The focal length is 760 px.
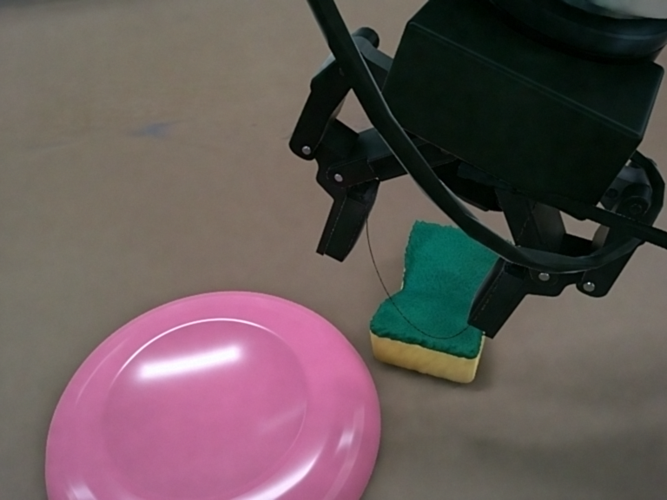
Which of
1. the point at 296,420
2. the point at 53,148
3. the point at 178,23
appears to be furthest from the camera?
the point at 178,23

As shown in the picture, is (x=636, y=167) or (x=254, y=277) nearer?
(x=636, y=167)

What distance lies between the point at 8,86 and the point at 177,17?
0.616 ft

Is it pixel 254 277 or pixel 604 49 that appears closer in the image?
pixel 604 49

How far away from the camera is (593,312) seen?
0.49 metres

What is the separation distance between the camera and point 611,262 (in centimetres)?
31.4

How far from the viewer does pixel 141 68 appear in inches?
29.47

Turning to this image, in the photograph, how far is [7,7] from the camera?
862 millimetres

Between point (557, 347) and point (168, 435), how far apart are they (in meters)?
0.24

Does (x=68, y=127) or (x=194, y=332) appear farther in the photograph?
(x=68, y=127)

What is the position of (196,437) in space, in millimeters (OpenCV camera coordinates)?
(-76, 105, 425)

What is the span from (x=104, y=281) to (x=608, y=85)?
16.20 inches

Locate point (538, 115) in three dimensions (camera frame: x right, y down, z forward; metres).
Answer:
(0.060, -0.040, 0.224)

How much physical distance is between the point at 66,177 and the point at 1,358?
185 millimetres

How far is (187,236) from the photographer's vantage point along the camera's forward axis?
576 mm

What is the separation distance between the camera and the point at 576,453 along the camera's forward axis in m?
0.43

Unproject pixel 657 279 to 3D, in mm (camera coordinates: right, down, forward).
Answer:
(216, 19, 510)

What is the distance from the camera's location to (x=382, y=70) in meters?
0.30

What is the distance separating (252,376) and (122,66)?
1.403ft

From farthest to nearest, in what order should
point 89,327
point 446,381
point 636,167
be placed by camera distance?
1. point 89,327
2. point 446,381
3. point 636,167

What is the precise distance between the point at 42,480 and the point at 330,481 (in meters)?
0.17

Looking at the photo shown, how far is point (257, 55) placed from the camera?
748 millimetres

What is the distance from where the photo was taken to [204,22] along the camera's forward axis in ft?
2.63
